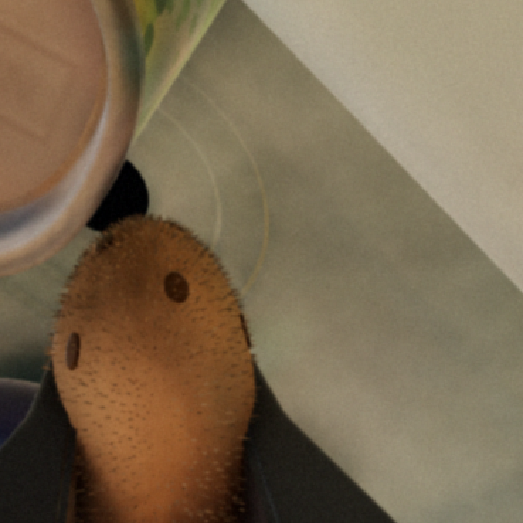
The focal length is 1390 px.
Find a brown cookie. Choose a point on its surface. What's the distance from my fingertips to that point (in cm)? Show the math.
Where the fingertips would meet: pixel (153, 352), depth ≈ 21.3 cm
Brown cookie: pixel (162, 398), depth ≈ 17.5 cm
Ahead = object depth − fingertip depth = 17.5 − 21.3 = -3.8 cm
Right of the fingertips ≈ -0.1 cm
Down from the fingertips ≈ 0.0 cm
Total distance = √(ahead² + right² + down²) = √((-3.8)² + (-0.1)² + 0.0²) = 3.8 cm
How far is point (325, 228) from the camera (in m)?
0.227
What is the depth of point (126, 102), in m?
0.151
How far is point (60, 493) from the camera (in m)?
0.168
